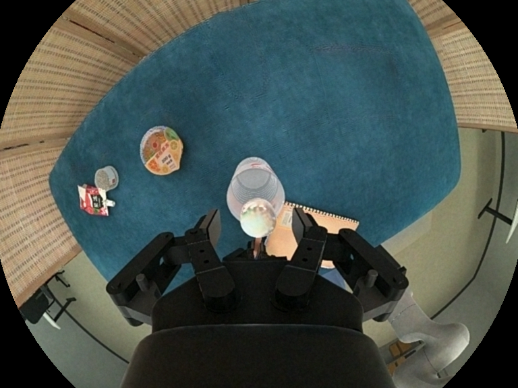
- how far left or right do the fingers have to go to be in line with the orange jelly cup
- Left 6.2 inches.
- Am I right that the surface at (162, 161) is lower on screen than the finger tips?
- No.
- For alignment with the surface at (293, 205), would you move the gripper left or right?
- Right.
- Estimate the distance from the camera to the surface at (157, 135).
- Around 11.3 inches.
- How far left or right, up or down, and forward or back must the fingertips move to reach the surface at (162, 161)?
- Left 6.7 inches, up 1.3 inches and forward 6.6 inches.
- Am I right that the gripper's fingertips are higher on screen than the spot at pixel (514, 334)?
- Yes.
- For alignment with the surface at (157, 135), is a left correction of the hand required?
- Yes.
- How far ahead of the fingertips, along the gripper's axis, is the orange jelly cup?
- Around 6.6 inches.
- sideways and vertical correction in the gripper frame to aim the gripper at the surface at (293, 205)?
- Right 3.1 inches and down 2.9 inches.
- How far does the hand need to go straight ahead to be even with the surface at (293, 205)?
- Around 8.7 inches.
